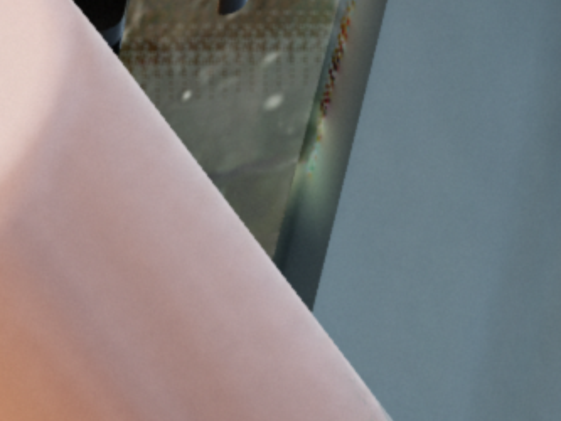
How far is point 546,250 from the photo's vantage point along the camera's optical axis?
0.740 meters

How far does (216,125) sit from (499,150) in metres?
0.121

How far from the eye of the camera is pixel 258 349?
0.379m

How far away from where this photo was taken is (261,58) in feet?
2.135

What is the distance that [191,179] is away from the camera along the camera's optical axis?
0.372 m

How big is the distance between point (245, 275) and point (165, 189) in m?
0.025

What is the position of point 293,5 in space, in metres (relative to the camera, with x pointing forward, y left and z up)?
(0.658, -0.003, 0.053)

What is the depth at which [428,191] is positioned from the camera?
0.687 metres

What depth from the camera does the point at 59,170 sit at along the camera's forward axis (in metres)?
0.340

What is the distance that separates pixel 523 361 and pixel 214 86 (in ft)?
0.424

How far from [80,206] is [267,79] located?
30.3 centimetres

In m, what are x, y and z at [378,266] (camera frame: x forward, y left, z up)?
(0.655, -0.025, -0.014)

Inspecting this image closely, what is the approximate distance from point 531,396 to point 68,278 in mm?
382

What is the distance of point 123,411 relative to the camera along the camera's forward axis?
0.360m

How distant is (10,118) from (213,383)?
0.055 m

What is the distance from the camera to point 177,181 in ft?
1.202

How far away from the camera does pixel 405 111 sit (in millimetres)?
681

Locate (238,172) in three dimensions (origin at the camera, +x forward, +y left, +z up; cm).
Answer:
(62.7, 1.0, 0.9)
